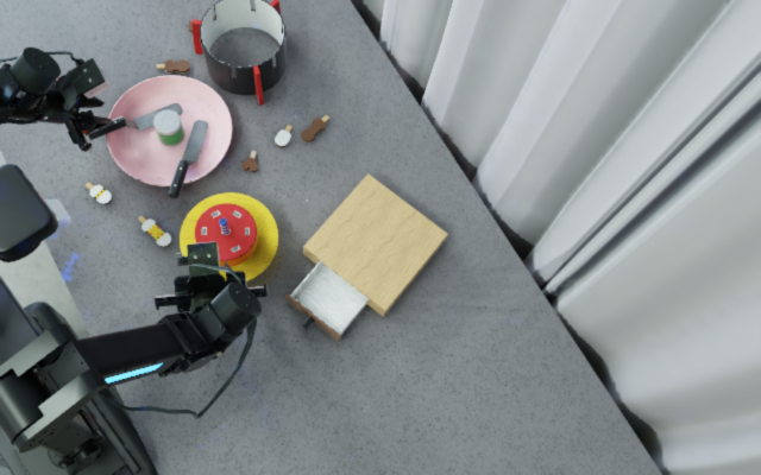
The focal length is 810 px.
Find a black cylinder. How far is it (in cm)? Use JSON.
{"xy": [202, 30], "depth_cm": 150.8}
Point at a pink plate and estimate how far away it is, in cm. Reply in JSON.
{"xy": [143, 144], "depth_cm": 151.4}
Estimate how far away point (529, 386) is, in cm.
143.2
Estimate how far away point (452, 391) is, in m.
1.417
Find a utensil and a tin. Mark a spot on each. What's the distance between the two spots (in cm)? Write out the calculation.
Utensil: pixel (194, 138), depth ≈ 152.3 cm
Tin: pixel (173, 133), depth ≈ 146.7 cm
Offset in the image plane ≈ 2.6 cm
Depth offset = 152.3 - 146.7 = 5.6 cm
Straight-line distance = √(offset in the image plane² + depth offset²) = √(2.6² + 5.6²) = 6.2 cm
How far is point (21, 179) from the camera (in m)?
1.056
